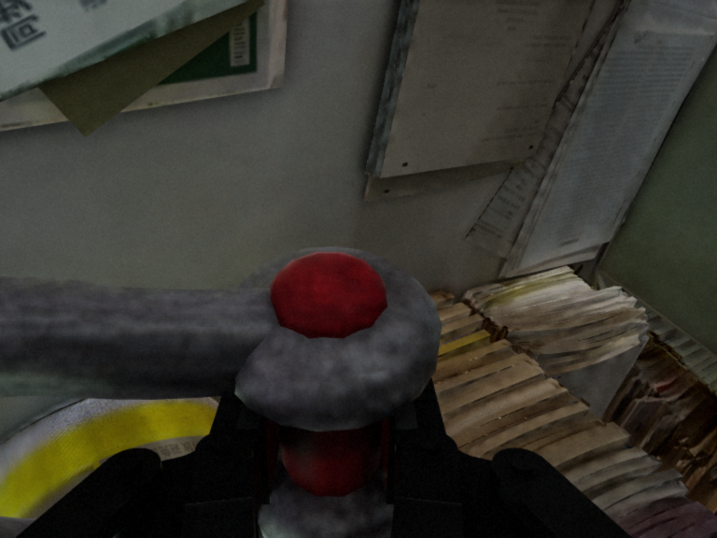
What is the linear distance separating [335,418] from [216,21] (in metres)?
0.291

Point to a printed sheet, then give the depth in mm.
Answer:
[504,205], 699 mm

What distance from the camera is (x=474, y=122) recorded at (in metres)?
0.566

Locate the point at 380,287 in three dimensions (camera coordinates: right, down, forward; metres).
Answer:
(0.005, 0.004, 0.134)

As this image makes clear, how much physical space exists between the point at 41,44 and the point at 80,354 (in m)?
0.232

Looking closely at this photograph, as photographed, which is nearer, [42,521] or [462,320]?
[42,521]

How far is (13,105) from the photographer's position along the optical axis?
0.326 metres

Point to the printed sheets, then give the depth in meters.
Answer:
[582, 253], 0.880 meters

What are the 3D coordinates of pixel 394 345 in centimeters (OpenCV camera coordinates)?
(0.7, 1.6, 12.8)

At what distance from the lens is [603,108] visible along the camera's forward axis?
0.700m

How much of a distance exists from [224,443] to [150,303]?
0.033 m

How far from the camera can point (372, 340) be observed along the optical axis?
127mm

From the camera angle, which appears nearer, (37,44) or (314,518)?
(314,518)

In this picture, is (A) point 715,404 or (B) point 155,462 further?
(A) point 715,404

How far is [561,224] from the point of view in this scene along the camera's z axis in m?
0.792

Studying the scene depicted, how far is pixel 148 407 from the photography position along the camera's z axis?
1.641ft

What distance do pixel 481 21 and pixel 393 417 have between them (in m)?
0.440

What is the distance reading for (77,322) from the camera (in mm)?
115

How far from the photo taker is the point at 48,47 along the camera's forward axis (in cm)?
28.8
